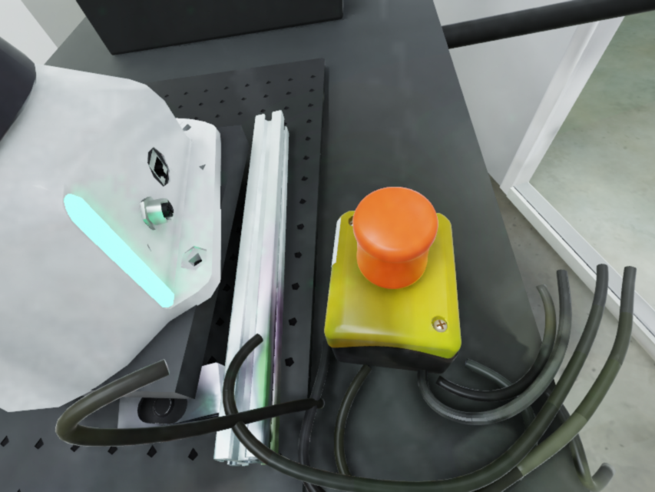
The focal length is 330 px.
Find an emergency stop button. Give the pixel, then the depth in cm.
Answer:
(391,250), 13.8 cm

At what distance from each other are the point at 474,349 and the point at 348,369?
0.078m

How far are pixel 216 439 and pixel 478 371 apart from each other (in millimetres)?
148

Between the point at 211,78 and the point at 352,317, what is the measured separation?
1.196ft

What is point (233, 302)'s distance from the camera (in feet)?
0.659

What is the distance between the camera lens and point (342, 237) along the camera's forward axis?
0.196 m

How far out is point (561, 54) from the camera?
0.931m

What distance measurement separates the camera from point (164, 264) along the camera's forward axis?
17.9cm

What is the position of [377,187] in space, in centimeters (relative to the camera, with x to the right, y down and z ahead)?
(4.2, -5.0, 28.4)

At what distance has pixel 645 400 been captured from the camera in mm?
924

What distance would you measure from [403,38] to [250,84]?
19.5cm

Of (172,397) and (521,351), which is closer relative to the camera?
(172,397)

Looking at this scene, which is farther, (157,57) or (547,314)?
(157,57)

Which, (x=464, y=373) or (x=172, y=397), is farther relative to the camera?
(x=464, y=373)

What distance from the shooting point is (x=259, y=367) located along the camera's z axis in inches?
6.97

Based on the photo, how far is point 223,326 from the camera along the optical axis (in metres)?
0.219

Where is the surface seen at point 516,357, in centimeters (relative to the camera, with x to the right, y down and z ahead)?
(11.1, 6.6, 20.2)

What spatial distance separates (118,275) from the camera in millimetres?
142
